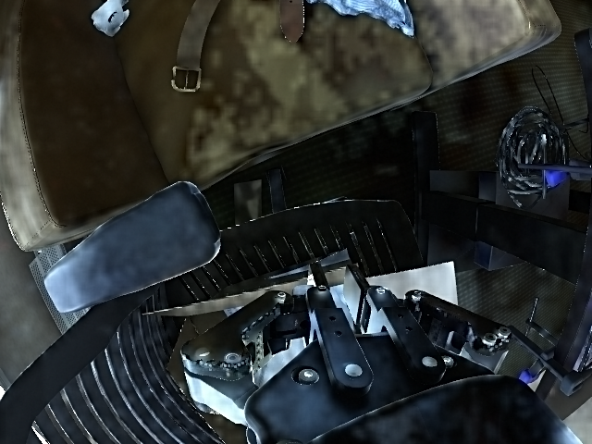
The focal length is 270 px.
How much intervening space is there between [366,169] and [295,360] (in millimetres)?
849

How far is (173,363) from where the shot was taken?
0.23 metres

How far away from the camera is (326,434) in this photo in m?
0.04

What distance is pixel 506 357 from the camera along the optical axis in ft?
3.49

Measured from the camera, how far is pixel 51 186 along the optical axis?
0.660ft

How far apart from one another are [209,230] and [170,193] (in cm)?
3.2

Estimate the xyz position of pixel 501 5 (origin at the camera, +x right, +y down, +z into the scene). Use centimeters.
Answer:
(24.9, -26.3, 17.7)

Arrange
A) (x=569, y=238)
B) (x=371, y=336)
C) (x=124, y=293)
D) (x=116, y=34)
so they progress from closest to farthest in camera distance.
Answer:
(x=371, y=336)
(x=124, y=293)
(x=569, y=238)
(x=116, y=34)

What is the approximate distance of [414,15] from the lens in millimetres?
351

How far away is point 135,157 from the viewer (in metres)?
0.36

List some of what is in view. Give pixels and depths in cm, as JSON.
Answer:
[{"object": "white clothes", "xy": [113, 16], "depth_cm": 33.7}, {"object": "brown strap", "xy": [189, 57], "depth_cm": 34.9}, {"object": "paper sheet", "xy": [331, 260], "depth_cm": 37.4}]

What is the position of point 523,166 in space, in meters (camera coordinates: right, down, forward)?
(0.287, -0.071, 0.248)

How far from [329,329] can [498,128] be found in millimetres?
1184

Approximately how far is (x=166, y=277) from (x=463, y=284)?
1.15 m

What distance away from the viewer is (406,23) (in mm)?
373

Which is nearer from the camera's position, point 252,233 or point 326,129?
point 252,233

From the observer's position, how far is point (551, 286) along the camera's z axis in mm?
986

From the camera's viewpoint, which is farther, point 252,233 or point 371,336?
point 252,233
